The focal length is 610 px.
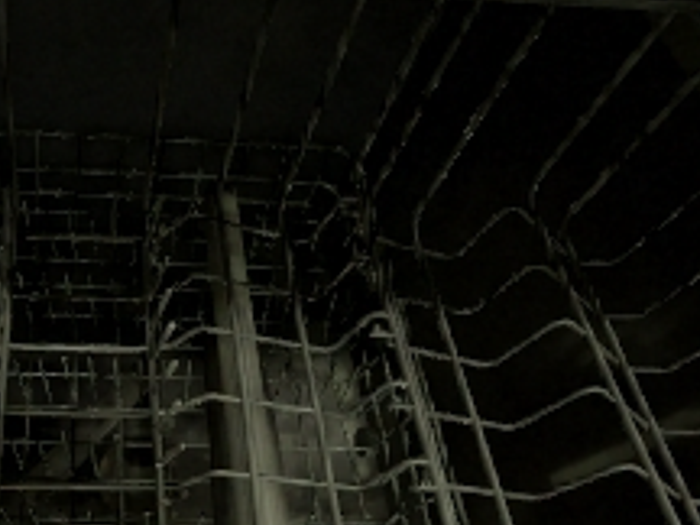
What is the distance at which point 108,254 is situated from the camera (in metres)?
0.764

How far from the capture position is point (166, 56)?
0.284 metres

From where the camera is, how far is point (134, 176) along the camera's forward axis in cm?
74.6

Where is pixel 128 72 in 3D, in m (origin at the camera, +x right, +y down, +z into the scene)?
(-0.236, -0.199, 0.648)

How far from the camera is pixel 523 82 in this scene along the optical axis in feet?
2.009

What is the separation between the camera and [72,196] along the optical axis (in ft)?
2.415

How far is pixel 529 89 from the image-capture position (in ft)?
1.984

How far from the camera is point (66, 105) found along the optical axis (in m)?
0.647

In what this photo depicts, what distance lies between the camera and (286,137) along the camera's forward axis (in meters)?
0.778

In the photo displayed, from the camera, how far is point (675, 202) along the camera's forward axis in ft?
1.569
